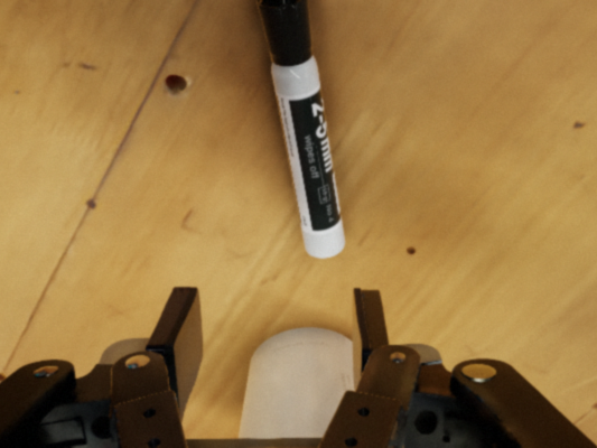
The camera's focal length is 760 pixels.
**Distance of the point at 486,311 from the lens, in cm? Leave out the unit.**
38.1

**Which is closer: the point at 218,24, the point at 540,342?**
point at 218,24

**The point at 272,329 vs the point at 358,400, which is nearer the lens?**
point at 358,400

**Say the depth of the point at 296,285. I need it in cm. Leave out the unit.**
36.4

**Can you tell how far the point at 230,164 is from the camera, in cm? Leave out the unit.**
32.0

